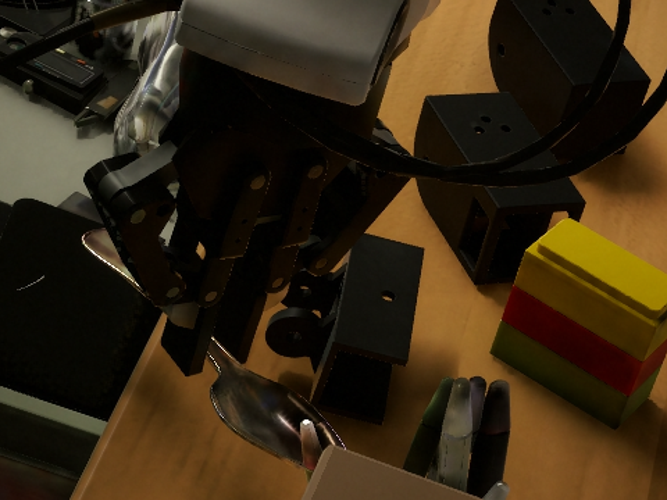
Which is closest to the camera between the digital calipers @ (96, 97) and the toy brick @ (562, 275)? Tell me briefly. the toy brick
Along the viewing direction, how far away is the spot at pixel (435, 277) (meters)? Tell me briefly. Close to 1.058 meters.
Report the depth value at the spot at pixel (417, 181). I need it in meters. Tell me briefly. Roughly 1.099 meters from the viewpoint.
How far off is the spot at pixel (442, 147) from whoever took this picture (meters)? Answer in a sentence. That's 1.075 meters.
